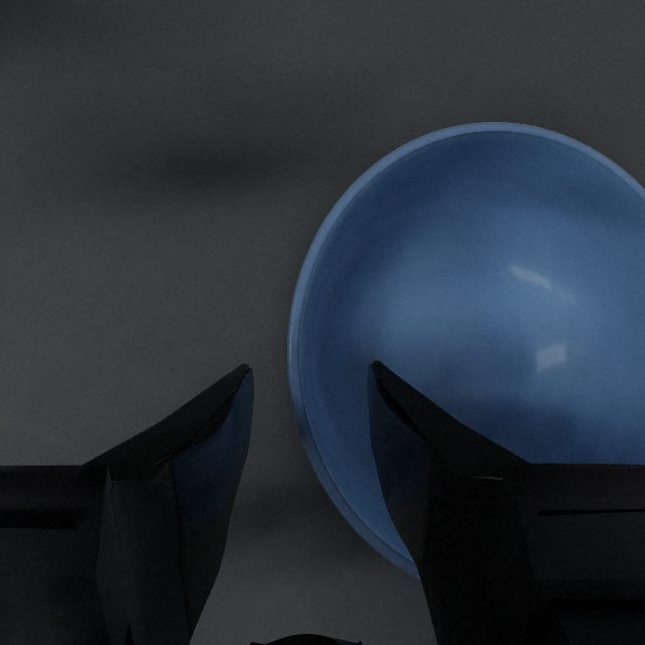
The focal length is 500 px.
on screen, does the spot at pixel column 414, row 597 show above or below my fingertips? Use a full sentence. In the photo, the spot at pixel column 414, row 597 is below the fingertips.
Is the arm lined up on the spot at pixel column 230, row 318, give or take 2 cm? No.
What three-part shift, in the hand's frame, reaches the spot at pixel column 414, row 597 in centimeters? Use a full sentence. The fingertips need to go 3.7 cm right, 10.3 cm down and 1.5 cm forward.
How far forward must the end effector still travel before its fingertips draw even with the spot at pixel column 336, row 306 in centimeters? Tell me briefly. Something like 4.8 cm.
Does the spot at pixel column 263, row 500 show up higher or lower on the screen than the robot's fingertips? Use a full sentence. In the photo, the spot at pixel column 263, row 500 appears lower than the robot's fingertips.
